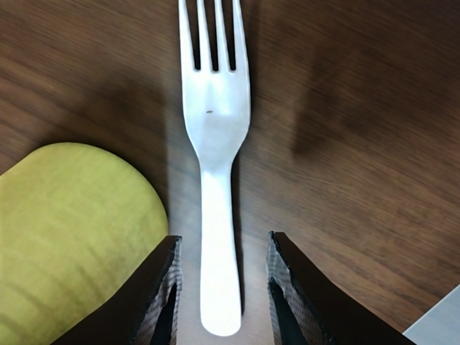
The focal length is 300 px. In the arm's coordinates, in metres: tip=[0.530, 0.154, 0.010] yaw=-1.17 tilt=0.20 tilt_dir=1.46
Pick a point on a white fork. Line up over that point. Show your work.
White fork: pixel (211, 132)
Going straight down, the gripper lands at: (230, 209)
Error right in the picture: about -0.008 m
Error up in the picture: about 0.030 m
Picture right, in the arm's axes = (cos(yaw), sin(yaw)) = (cos(-1.17), sin(-1.17)) = (0.390, -0.921)
Picture up, in the arm's axes = (-sin(yaw), cos(yaw)) = (0.921, 0.390)
Move = error right * picture right + error up * picture up = -0.008 * (0.390, -0.921) + 0.030 * (0.921, 0.390) = (0.025, 0.019) m
Goal = tip + move = (0.530, 0.154) + (0.025, 0.019) = (0.555, 0.173) m
Distance to move = sqrt(0.025^2 + 0.019^2) = 0.031 m
Lined up before the move (within 0.02 m)? 0.031 >= 0.02, so no
